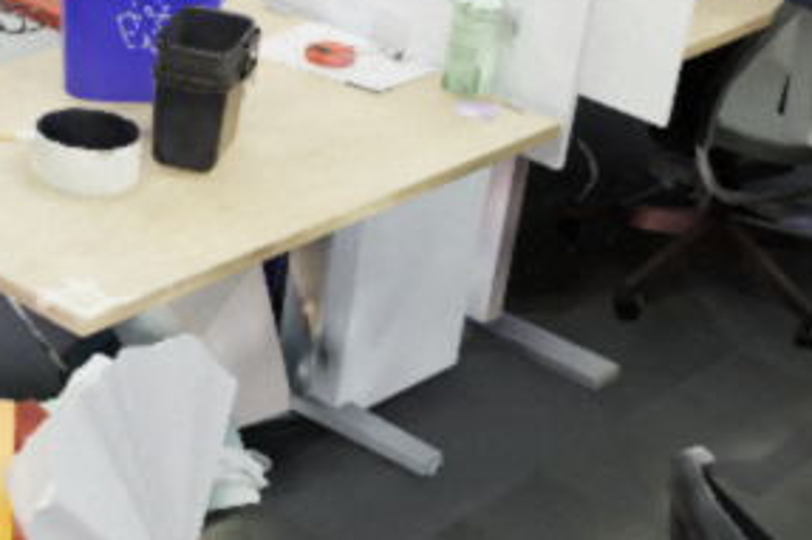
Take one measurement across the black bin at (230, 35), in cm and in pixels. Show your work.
Actual size ≈ 15.7 cm
Edges: (157, 33), (257, 53)
Apparent size = sqrt((257 - 157)^2 + (53 - 33)^2) = 102 px
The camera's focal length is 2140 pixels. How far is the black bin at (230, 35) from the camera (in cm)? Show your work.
Distance = focal length * actual size / apparent size = 2140 * 15.7 / 102 = 329.4 cm
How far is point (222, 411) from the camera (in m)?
2.63
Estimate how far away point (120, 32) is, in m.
3.48
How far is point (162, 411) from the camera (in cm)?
263.0
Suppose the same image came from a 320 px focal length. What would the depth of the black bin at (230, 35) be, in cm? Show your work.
Distance = focal length * actual size / apparent size = 320 * 15.7 / 102 = 49.3 cm
